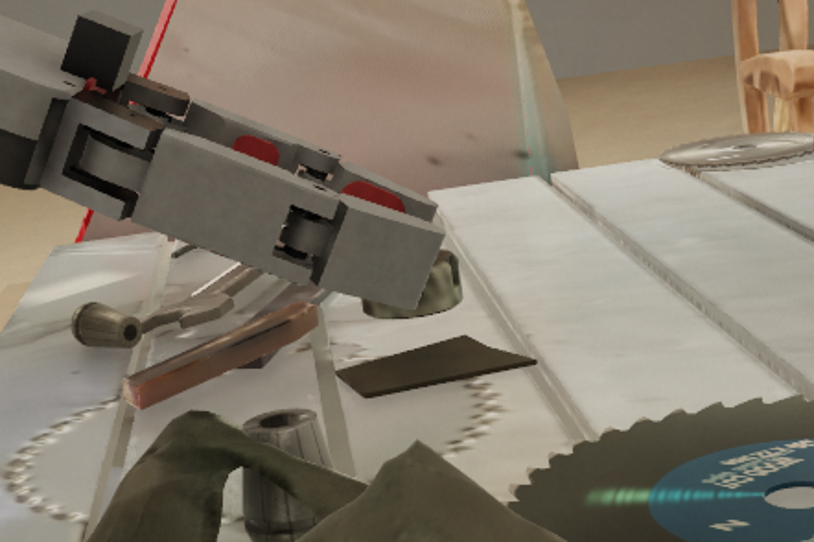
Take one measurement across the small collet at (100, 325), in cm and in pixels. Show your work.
True span ≈ 3.8 cm
Edge pixels: (70, 325), (141, 325)
Span in pixels = 141 − 70 = 71 px
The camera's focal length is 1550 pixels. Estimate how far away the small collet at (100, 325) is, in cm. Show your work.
Depth = focal length × true span ÷ span in pixels = 1550 × 3.8 ÷ 71 = 83.0 cm
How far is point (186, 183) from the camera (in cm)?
59.1
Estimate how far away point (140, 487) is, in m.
0.488
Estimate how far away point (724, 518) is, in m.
0.469
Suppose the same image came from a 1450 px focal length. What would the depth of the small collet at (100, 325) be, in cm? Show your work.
Depth = focal length × true span ÷ span in pixels = 1450 × 3.8 ÷ 71 = 77.6 cm
